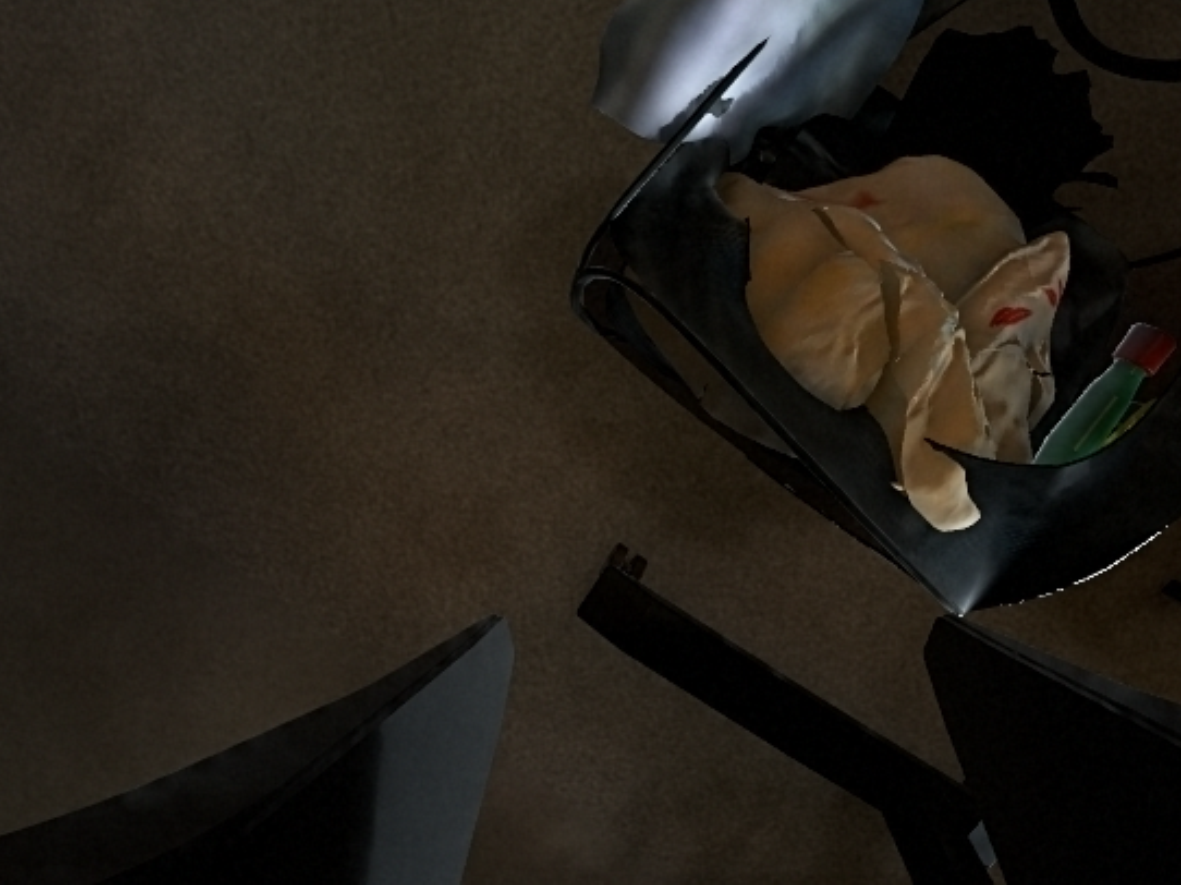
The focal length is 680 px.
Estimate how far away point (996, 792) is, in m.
0.09
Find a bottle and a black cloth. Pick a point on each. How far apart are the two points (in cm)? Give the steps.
Bottle: at (1114, 389), depth ≈ 50.5 cm
Black cloth: at (1014, 112), depth ≈ 51.8 cm
Offset in the image plane ≈ 22.2 cm
Depth offset = 51.8 - 50.5 = 1.3 cm
Straight-line distance = √(offset in the image plane² + depth offset²) = √(22.2² + 1.3²) = 22.2 cm
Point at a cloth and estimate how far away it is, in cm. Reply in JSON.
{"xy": [661, 27], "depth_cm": 30.1}
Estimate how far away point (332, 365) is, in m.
0.91
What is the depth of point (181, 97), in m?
0.86
